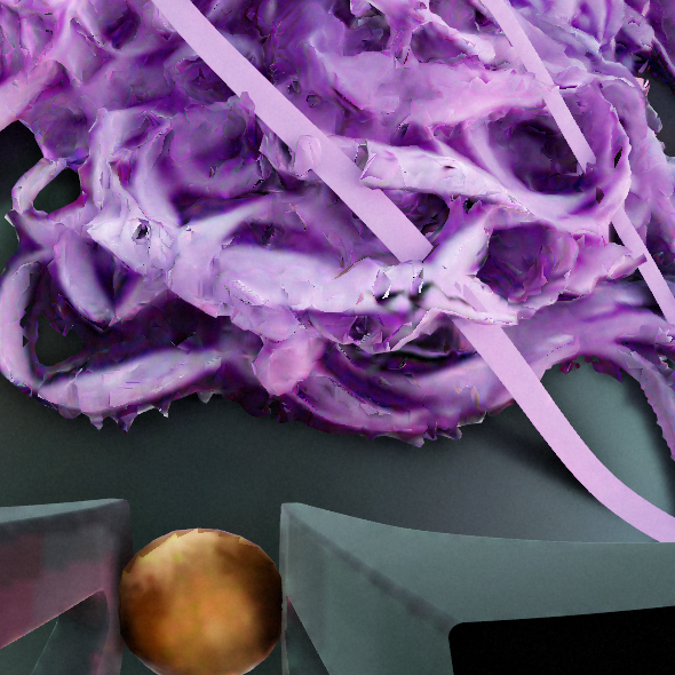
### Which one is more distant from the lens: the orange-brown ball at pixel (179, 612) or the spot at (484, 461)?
The spot at (484, 461) is more distant.

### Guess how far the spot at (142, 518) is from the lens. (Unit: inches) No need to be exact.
Around 5 inches.

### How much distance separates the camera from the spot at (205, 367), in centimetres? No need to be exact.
About 12 centimetres from the camera.

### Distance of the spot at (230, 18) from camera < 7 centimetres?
no

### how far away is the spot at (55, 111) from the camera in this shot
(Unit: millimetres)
Close to 132 millimetres.

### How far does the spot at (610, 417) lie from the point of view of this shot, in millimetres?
I'd say 145 millimetres.

